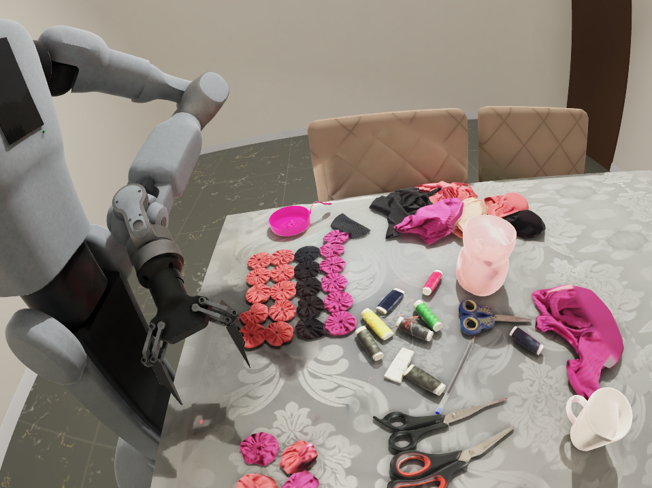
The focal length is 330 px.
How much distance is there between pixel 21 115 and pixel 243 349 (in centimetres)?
41.3

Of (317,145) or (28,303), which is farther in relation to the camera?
(317,145)

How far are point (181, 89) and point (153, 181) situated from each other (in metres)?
0.270

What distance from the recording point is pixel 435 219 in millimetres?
648

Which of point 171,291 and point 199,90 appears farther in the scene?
point 199,90

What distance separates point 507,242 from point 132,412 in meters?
0.761

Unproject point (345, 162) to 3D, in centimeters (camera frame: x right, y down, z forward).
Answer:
(5.2, -21.7, 84.4)

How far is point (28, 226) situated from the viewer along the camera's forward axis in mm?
284

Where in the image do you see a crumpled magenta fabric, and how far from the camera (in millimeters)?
(572, 303), 423 millimeters

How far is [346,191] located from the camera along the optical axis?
88.0 cm

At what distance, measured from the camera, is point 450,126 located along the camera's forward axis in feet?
2.618

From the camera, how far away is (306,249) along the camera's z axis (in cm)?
67.1

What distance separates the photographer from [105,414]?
1.614 ft

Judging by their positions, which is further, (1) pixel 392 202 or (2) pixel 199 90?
(1) pixel 392 202

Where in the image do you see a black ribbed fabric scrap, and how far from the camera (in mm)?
[341,224], 733 mm

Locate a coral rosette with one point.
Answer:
(297,463)

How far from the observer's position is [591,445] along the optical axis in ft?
0.803

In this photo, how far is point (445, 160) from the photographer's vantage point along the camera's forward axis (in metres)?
0.840

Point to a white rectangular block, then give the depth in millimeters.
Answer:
(392, 375), 422 millimeters

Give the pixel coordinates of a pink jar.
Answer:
(484, 239)

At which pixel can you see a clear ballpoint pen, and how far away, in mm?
(444,400), 375 mm

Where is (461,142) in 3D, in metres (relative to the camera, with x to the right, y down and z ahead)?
(0.372, -0.279, 0.816)

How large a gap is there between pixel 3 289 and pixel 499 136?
3.775ft
